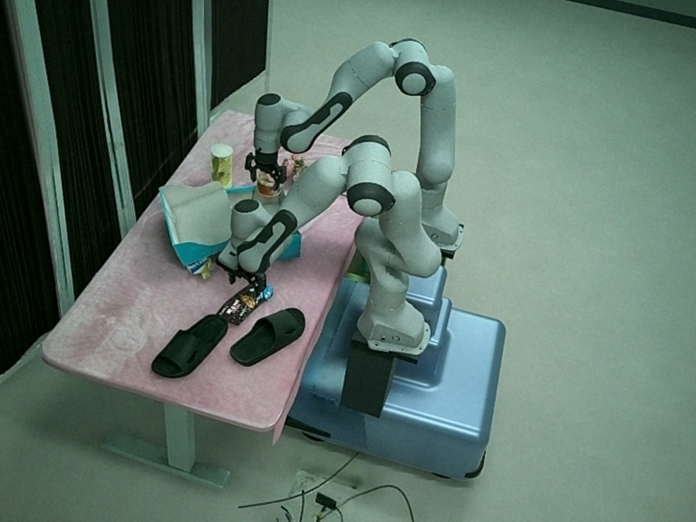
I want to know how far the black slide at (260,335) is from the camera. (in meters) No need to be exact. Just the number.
2.4

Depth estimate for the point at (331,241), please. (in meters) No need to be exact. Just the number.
2.8

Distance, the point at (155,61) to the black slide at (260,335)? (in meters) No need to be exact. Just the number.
1.3

